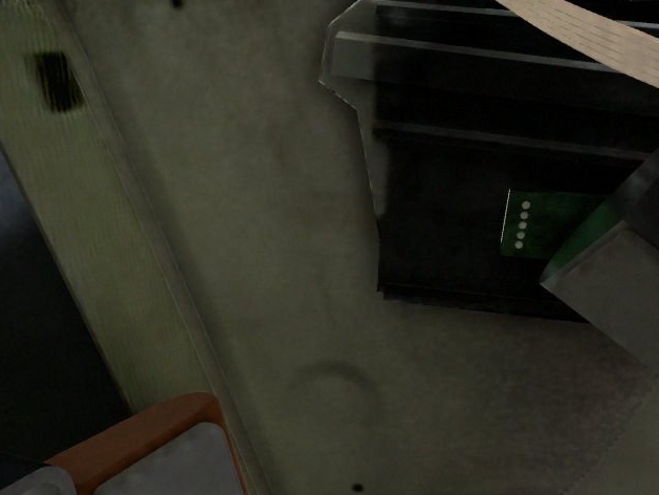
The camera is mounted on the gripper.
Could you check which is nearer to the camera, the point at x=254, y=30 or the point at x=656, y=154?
point at x=656, y=154
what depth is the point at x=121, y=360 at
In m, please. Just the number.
0.133
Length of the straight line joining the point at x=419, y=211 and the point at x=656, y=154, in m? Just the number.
0.042
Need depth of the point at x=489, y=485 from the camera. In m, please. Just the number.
0.170
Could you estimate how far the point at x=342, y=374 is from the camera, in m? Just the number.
0.165
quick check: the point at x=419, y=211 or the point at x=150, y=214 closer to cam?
point at x=419, y=211
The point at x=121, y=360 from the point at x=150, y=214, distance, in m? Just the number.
0.038
